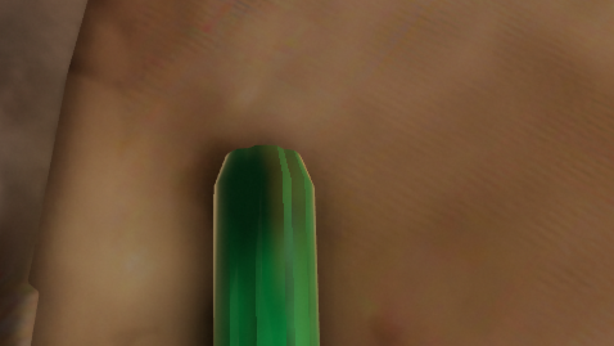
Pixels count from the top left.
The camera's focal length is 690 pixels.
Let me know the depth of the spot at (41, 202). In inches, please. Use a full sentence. The range from the camera to the spot at (41, 202) is 5.0 in.
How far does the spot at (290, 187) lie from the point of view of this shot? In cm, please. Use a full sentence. The depth of the spot at (290, 187) is 11.8 cm.
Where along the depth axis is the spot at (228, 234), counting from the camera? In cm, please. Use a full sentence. The distance between the lens and the spot at (228, 234) is 11.4 cm.
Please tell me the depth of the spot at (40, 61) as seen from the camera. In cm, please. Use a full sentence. The camera is separated from the spot at (40, 61) by 13.5 cm.
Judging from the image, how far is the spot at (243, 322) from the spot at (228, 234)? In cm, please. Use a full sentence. Measured point to point, the spot at (243, 322) and the spot at (228, 234) are 1.5 cm apart.
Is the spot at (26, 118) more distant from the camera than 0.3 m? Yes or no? No.
